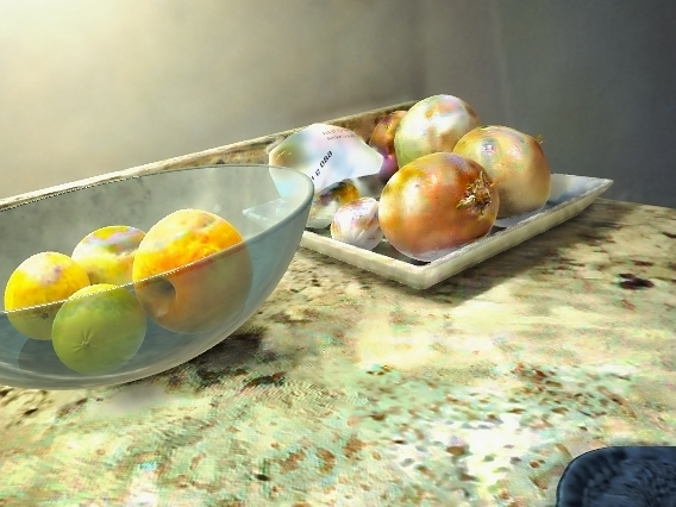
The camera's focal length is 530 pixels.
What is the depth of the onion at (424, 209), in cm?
41.6
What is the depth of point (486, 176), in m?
0.402
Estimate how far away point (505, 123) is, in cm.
86.9
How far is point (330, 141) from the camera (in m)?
0.551
